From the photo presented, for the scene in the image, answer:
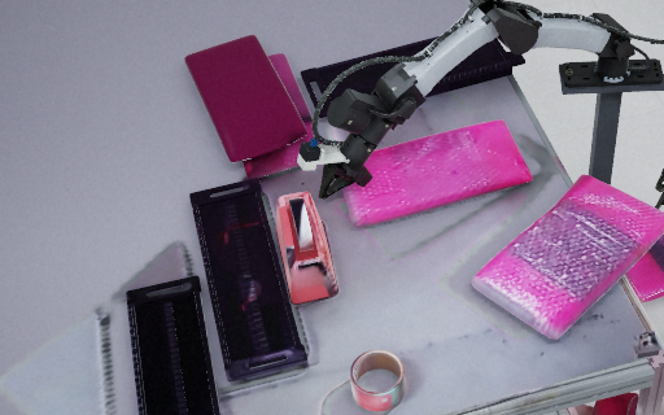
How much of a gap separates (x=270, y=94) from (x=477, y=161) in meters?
0.468

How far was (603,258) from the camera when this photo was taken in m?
1.951

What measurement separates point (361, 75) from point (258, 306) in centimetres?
63.7

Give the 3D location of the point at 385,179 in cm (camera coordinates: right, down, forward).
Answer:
(10.4, -5.4, 213.7)

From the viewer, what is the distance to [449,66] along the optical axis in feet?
6.680

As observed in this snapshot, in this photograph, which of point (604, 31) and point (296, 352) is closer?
point (296, 352)

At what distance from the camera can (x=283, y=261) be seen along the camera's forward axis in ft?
6.747

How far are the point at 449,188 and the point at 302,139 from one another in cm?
33.2

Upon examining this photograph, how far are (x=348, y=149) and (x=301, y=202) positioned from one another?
15.5 centimetres

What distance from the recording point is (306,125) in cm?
227.1

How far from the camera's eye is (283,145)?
2.220 meters

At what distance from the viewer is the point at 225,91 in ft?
7.659

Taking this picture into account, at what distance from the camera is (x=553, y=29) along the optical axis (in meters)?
2.094

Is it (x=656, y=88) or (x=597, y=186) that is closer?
(x=597, y=186)

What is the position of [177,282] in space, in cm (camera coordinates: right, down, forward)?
(-28.4, 13.7, 202.5)

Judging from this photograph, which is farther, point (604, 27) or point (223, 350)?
point (604, 27)

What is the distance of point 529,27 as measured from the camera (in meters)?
2.034
